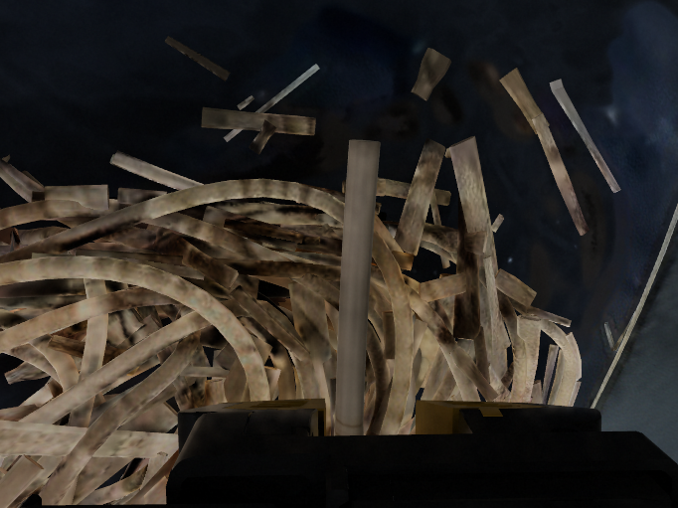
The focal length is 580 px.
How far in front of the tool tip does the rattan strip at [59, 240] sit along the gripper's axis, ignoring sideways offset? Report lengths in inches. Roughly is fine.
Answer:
Estimated 1 in.
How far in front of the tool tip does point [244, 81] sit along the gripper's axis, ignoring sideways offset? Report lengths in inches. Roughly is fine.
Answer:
Estimated 7 in.
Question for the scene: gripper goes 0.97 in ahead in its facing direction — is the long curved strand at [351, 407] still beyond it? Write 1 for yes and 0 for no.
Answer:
1
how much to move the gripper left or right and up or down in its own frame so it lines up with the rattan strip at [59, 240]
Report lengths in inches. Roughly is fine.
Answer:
You'd move 4 in left and 2 in up.
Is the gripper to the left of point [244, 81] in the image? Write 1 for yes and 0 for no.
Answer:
0
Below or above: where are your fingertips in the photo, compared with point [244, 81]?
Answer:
The fingertips appear below point [244, 81] in the photo.
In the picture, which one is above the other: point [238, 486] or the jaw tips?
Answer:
In the picture, the jaw tips are above point [238, 486].
